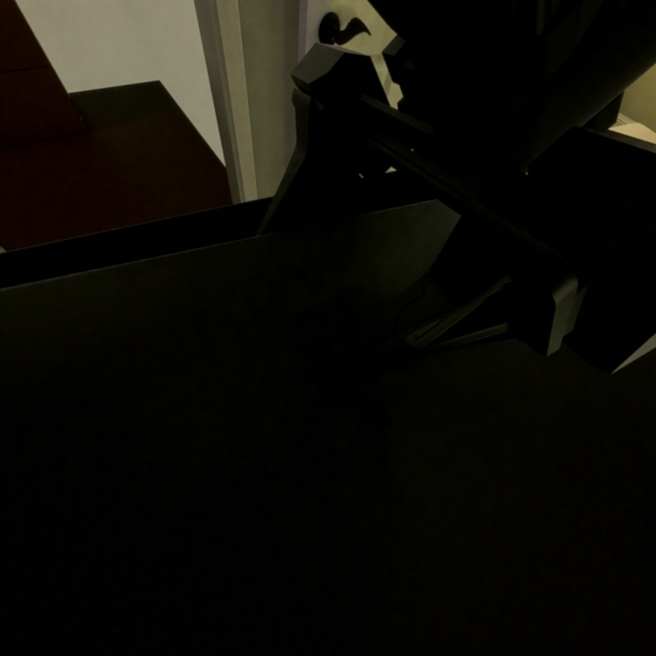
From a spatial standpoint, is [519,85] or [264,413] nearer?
[519,85]

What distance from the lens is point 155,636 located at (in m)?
0.08

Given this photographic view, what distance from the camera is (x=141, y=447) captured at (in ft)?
0.33

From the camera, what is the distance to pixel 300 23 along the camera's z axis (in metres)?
0.72

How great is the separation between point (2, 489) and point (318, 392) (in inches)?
4.11

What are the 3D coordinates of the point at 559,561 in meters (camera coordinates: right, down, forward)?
(0.081, 0.082, 0.100)

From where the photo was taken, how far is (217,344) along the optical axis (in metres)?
0.12

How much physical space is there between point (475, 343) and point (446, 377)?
0.03 meters

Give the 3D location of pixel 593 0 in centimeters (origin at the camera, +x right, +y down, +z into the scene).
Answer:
(6.6, -8.2, 7.2)

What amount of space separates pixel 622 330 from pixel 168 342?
0.14 m

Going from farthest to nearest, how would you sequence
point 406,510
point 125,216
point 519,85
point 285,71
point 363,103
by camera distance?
point 125,216 → point 285,71 → point 363,103 → point 406,510 → point 519,85

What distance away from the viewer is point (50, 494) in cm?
9.1

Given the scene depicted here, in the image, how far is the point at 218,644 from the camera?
0.08m

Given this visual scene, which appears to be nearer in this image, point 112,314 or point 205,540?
point 205,540

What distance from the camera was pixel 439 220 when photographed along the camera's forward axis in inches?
6.87

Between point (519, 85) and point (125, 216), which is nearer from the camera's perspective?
point (519, 85)

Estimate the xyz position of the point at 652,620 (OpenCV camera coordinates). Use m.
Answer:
(0.108, 0.098, 0.096)

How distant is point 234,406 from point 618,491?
0.508 feet

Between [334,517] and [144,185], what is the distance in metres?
2.02

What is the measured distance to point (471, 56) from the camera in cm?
8.2

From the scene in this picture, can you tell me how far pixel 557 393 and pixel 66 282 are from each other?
8.79 inches

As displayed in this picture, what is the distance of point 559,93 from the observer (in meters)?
0.09

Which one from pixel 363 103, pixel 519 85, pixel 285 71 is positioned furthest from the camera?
pixel 285 71
